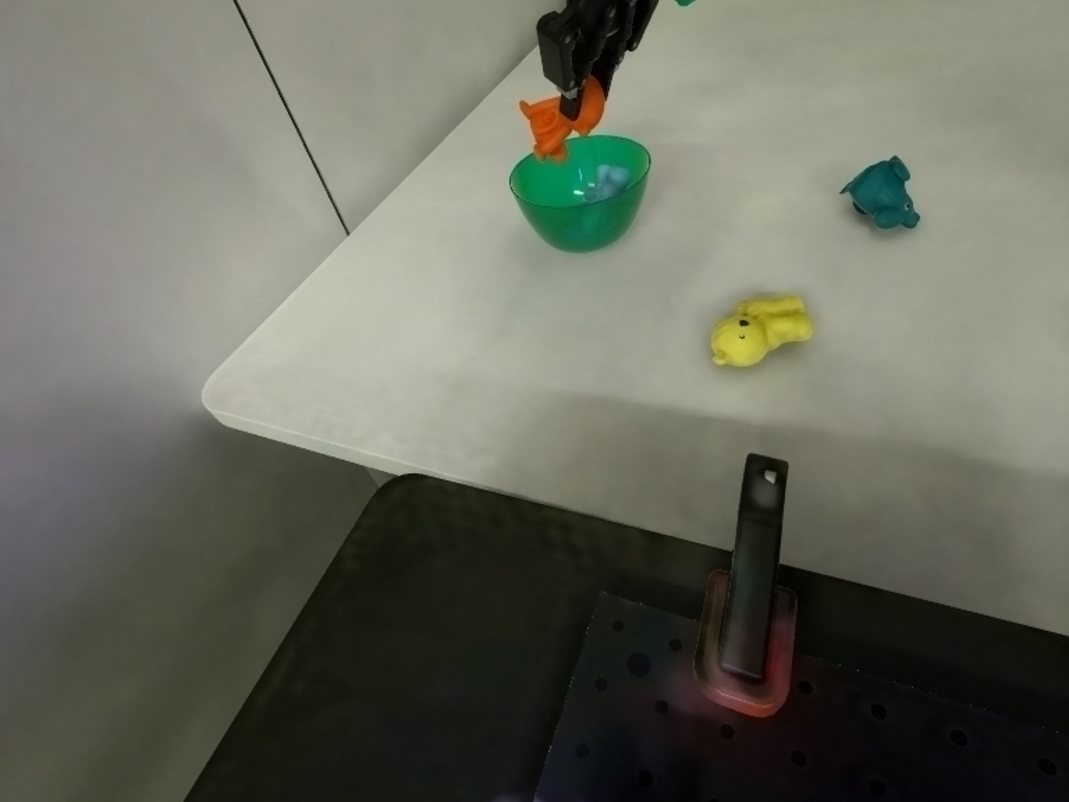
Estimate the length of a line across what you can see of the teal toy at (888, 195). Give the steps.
Actual size ≈ 7.6 cm
Opposite edges: (863, 170), (917, 223)
Apparent size = √((917 - 863)² + (223 - 170)²) = 76 px
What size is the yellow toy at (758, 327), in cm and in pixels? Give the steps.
Actual size ≈ 8.2 cm
Opposite edges: (712, 348), (803, 307)
Apparent size = √((803 - 712)² + (348 - 307)²) = 100 px
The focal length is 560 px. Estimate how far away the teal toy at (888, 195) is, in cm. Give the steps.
Distance = focal length · actual size / apparent size = 560 · 7.6 / 76 = 56.0 cm
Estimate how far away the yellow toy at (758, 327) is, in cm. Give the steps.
Distance = focal length · actual size / apparent size = 560 · 8.2 / 100 = 45.9 cm
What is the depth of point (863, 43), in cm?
86.6
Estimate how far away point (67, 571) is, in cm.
52.2
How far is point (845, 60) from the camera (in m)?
0.839
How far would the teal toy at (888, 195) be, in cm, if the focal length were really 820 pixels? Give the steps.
Distance = focal length · actual size / apparent size = 820 · 7.6 / 76 = 82.0 cm
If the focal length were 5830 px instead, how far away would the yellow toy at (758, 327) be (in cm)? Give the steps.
Distance = focal length · actual size / apparent size = 5830 · 8.2 / 100 = 478.1 cm
